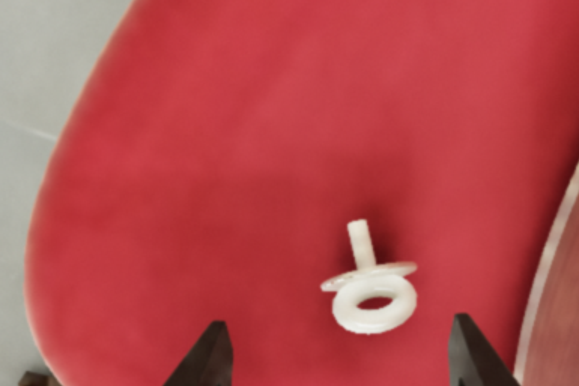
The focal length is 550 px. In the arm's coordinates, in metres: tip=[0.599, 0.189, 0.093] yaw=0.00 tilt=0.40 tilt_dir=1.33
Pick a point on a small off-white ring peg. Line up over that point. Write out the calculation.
Small off-white ring peg: pixel (388, 277)
Going straight down, the gripper lands at: (331, 289)
Error right in the image ≈ 0.016 m
Error up in the image ≈ 0.006 m
Image right, in the arm's axes = (cos(yaw), sin(yaw)) = (cos(0.00), sin(0.00)) = (1.000, 0.000)
Image up, in the arm's axes = (-sin(yaw), cos(yaw)) = (0.000, 1.000)
Move = error right · image right + error up · image up = 0.016 · (1.000, 0.000) + 0.006 · (0.000, 1.000) = (0.016, 0.006) m
Target = tip + move = (0.599, 0.189) + (0.016, 0.006) = (0.615, 0.195) m
Distance to move = √(0.016² + 0.006²) = 0.017 m
Already lined up (within 0.02 m)? 0.017 < 0.02, so yes
